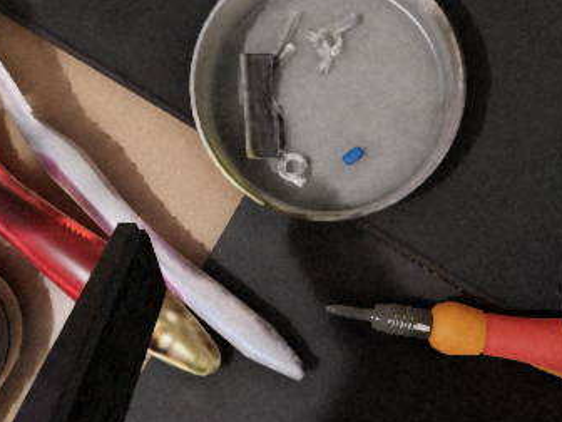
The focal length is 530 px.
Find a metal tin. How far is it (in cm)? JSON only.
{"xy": [407, 54], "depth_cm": 18.8}
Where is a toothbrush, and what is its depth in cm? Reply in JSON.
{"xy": [77, 166], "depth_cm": 17.2}
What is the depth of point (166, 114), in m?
0.191
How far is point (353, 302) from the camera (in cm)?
18.4
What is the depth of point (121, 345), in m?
0.105
